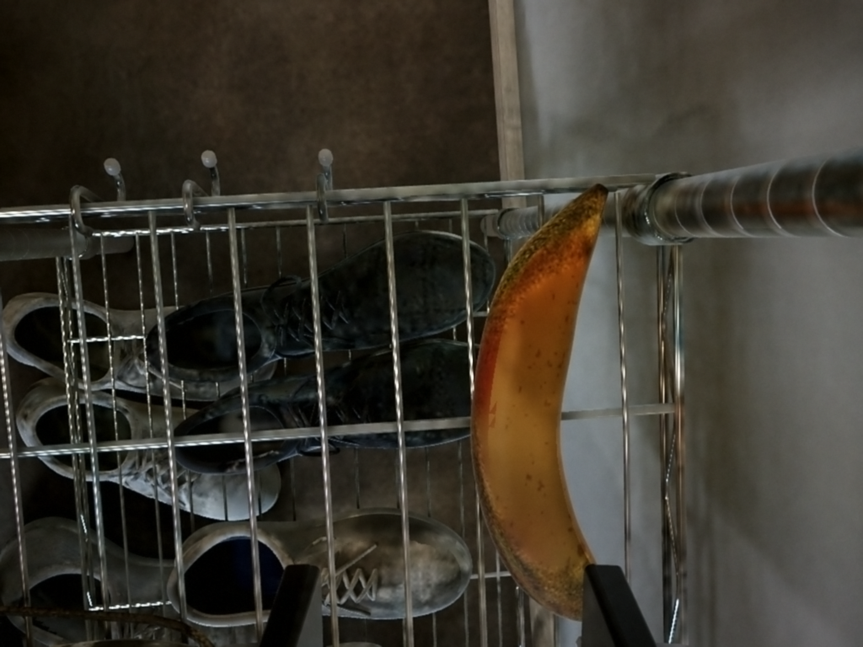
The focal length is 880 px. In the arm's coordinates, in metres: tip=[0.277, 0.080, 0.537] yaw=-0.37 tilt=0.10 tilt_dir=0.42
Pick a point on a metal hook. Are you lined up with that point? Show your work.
Metal hook: pixel (74, 212)
Where the gripper would land: (387, 326)
Error right in the picture ≈ -0.126 m
Error up in the picture ≈ 0.082 m
Picture right, in the arm's axes = (cos(yaw), sin(yaw)) = (cos(-0.37), sin(-0.37)) = (0.932, -0.362)
Picture up, in the arm's axes = (-sin(yaw), cos(yaw)) = (0.362, 0.932)
Move = error right × picture right + error up × picture up = -0.126 × (0.932, -0.362) + 0.082 × (0.362, 0.932) = (-0.088, 0.122) m
New position = tip + move = (0.277, 0.080) + (-0.088, 0.122) = (0.189, 0.202) m
Distance to move = √((-0.088)² + 0.122²) = 0.150 m
Lined up (within 0.02 m)? 0.150 ≥ 0.02, so no
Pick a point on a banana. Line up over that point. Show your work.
Banana: pixel (521, 389)
Where the gripper would land: (387, 326)
Error right in the picture ≈ 0.039 m
Error up in the picture ≈ 0.017 m, ignoring height (the point only appears below the landing spot because of the viewpoint)
Picture right, in the arm's axes = (cos(yaw), sin(yaw)) = (cos(-0.37), sin(-0.37)) = (0.932, -0.362)
Picture up, in the arm's axes = (-sin(yaw), cos(yaw)) = (0.362, 0.932)
Move = error right × picture right + error up × picture up = 0.039 × (0.932, -0.362) + 0.017 × (0.362, 0.932) = (0.043, 0.002) m
New position = tip + move = (0.277, 0.080) + (0.043, 0.002) = (0.320, 0.082) m
Distance to move = √(0.043² + 0.002²) = 0.043 m
Lined up before moving (within 0.02 m)? 0.043 ≥ 0.02, so no
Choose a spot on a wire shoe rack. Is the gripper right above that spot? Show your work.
Wire shoe rack: pixel (830, 189)
Where the gripper would land: (387, 326)
Error right in the picture ≈ 0.093 m
Error up in the picture ≈ 0.083 m
Picture right, in the arm's axes = (cos(yaw), sin(yaw)) = (cos(-0.37), sin(-0.37)) = (0.932, -0.362)
Picture up, in the arm's axes = (-sin(yaw), cos(yaw)) = (0.362, 0.932)
Move = error right × picture right + error up × picture up = 0.093 × (0.932, -0.362) + 0.083 × (0.362, 0.932) = (0.117, 0.044) m
New position = tip + move = (0.277, 0.080) + (0.117, 0.044) = (0.394, 0.124) m
Distance to move = √(0.117² + 0.044²) = 0.125 m
Lined up (within 0.02 m)? 0.125 ≥ 0.02, so no
